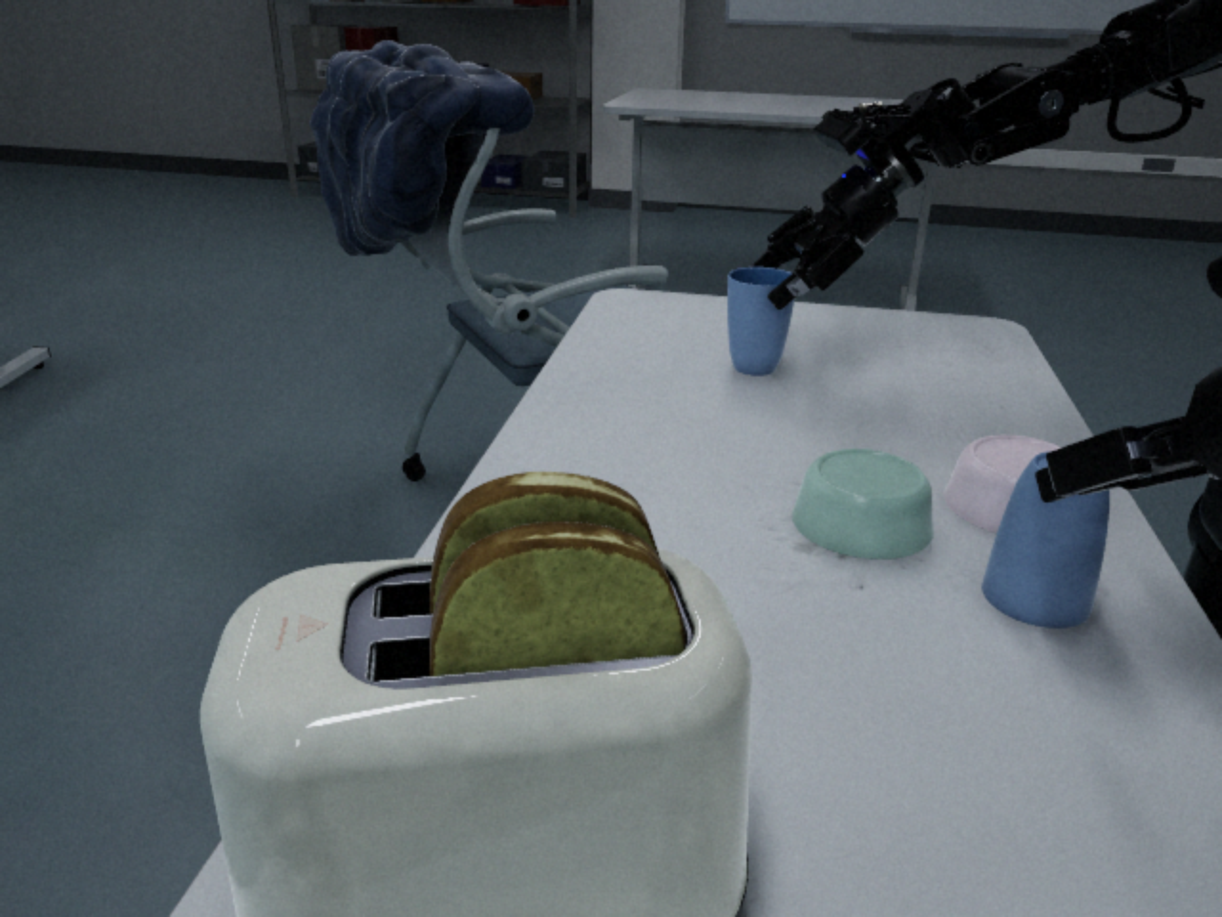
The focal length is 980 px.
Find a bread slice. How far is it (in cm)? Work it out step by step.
Pixel: (569, 564)
Edges: (435, 603), (670, 583)
Size in the image = sqrt((670 - 435)^2 + (603 - 583)^2) = 236 px
Actual size ≈ 9.3 cm
Distance from the camera = focal length * actual size / size in the image = 980 * 9.3 / 236 = 38.6 cm
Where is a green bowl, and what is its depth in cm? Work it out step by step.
Pixel: (884, 497)
Edges: (794, 504), (931, 504)
Size in the image = 931 - 794 = 137 px
Actual size ≈ 10.8 cm
Distance from the camera = focal length * actual size / size in the image = 980 * 10.8 / 137 = 77.3 cm
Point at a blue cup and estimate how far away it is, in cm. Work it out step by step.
Pixel: (751, 291)
Edges: (760, 267), (760, 376)
Size in the image = 376 - 267 = 109 px
Actual size ≈ 12.6 cm
Distance from the camera = focal length * actual size / size in the image = 980 * 12.6 / 109 = 113.3 cm
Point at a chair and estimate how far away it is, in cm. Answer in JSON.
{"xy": [377, 123], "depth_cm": 172.0}
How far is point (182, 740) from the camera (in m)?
1.63
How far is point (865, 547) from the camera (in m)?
0.76
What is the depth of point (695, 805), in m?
0.40
